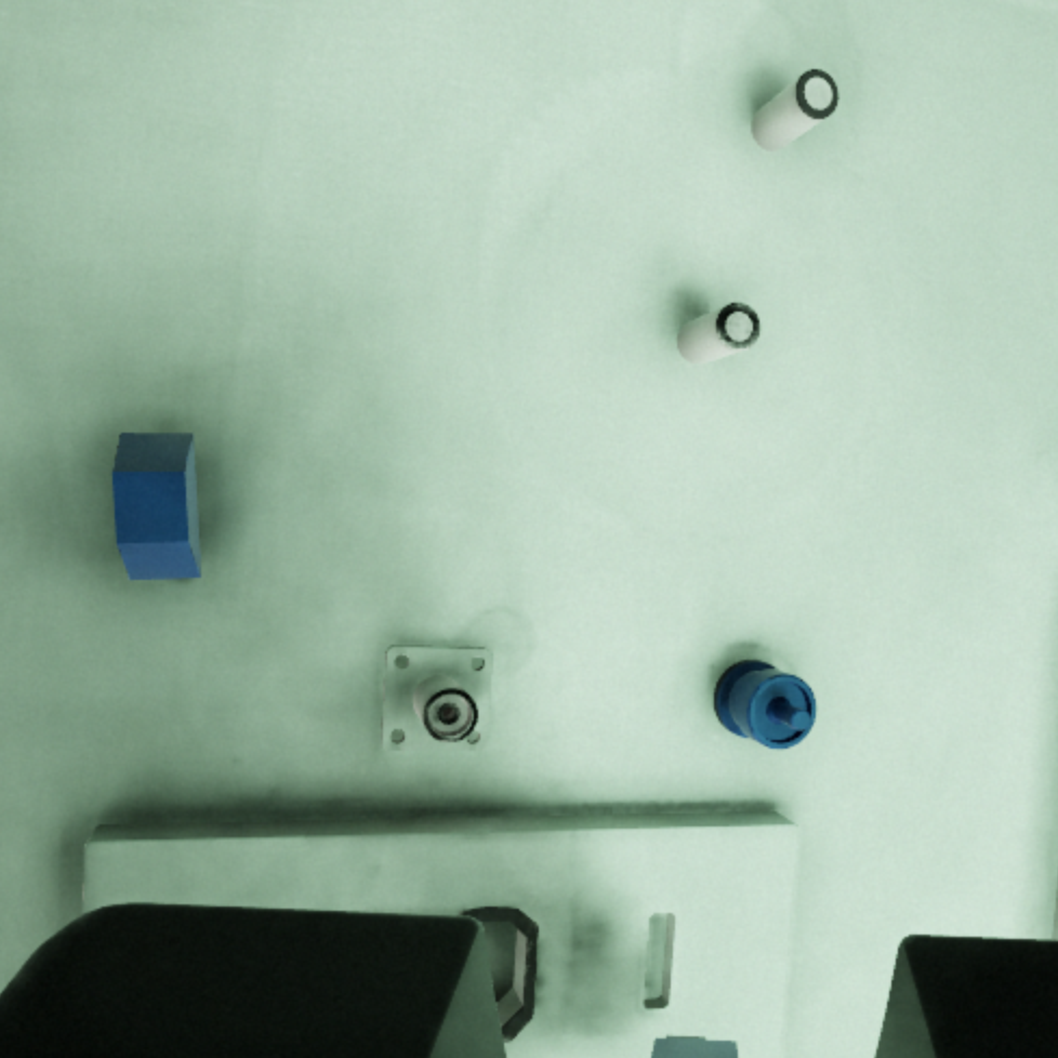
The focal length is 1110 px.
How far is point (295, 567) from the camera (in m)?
0.18
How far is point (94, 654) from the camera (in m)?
0.17
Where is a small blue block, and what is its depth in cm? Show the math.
Pixel: (150, 459)
Endpoints: (151, 433), (159, 579)
Apparent size = √((159 - 151)² + (579 - 433)²) = 146 px
True size ≈ 2.1 cm
Depth = focal length · true size / apparent size = 1110 · 2.1 / 146 = 16.0 cm
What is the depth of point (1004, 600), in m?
0.22
